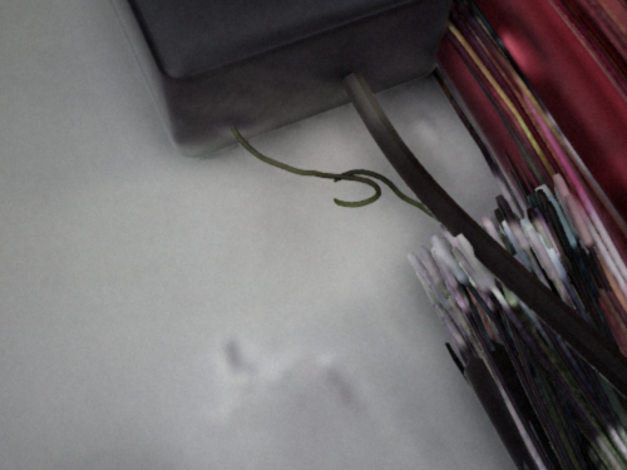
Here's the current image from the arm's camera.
How much distance separates the camera from point column 488, row 331 in cm?
=> 21.8 centimetres
What is the distance between the camera and point column 558, row 169 in cm?
=> 21.7 centimetres
Which one is closer up, point column 286, row 35 or point column 429, row 65?
=> Point column 286, row 35
What's the distance to the black cord located at column 394, row 147 from the camera position in cm?
=> 21.9 centimetres
Identify the one closer to the camera: point column 620, row 318 or point column 459, row 75.
=> Point column 620, row 318
Along the viewing direction, how far away is point column 625, row 197 in cm?
=> 20.6 centimetres
Compute the norm of the vector from the black cord located at column 394, row 147 to point column 558, row 169. (in cm)
=> 3.7 centimetres
Determine the distance from point column 625, row 197 to point column 620, row 318. (in cm)
=> 2.6 centimetres
